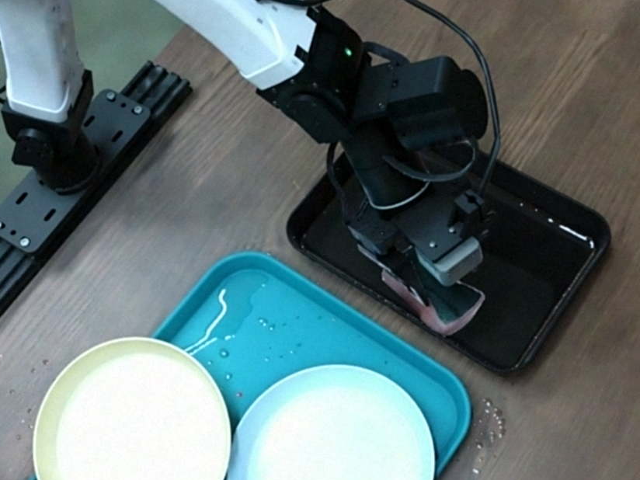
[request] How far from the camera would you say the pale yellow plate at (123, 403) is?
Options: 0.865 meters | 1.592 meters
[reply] 0.865 meters
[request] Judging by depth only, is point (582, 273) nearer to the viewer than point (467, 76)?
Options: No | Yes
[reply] No
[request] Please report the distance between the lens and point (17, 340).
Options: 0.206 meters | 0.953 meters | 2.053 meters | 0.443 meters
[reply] 0.953 meters
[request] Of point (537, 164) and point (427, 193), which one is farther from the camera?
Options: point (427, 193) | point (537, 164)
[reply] point (537, 164)
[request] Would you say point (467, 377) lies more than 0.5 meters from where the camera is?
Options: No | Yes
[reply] Yes
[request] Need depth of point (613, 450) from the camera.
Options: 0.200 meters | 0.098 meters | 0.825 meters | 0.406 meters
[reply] 0.825 meters
